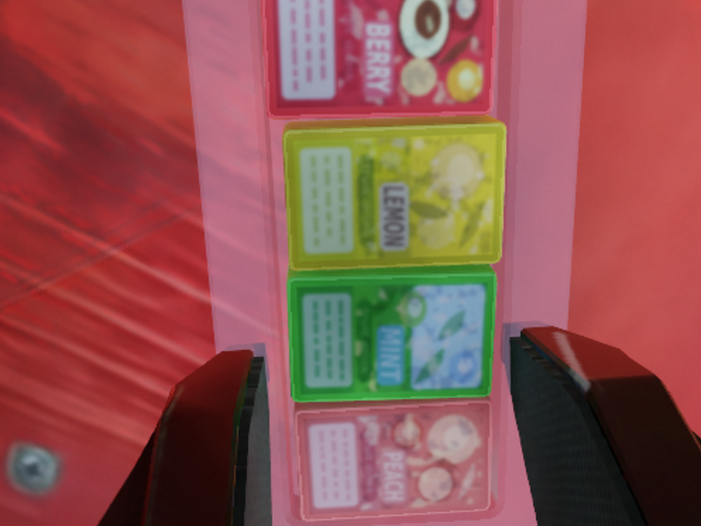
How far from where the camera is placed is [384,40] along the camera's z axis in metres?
0.093

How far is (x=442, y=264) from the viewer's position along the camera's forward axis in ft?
0.328

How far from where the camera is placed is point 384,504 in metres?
0.108

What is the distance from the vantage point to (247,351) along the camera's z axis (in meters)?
0.101

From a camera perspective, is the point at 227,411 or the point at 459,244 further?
the point at 459,244

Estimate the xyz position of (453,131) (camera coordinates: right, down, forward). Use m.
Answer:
(0.011, -0.014, 0.096)

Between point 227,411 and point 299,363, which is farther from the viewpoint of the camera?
point 299,363

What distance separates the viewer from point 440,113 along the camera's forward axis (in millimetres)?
95

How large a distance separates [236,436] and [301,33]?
0.044 m

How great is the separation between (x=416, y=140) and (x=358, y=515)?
0.049 m

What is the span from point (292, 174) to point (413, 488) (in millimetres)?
43

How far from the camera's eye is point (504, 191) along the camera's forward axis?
0.323 feet

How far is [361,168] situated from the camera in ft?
0.316

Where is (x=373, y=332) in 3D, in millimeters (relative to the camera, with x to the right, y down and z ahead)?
(3, 8, 102)

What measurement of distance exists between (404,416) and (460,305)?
0.016 m

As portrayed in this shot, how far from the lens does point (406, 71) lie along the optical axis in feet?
0.308

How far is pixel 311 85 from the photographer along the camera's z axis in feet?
0.308

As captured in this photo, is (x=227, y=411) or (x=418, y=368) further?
(x=418, y=368)

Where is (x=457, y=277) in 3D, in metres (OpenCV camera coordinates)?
(0.013, 0.002, 0.100)
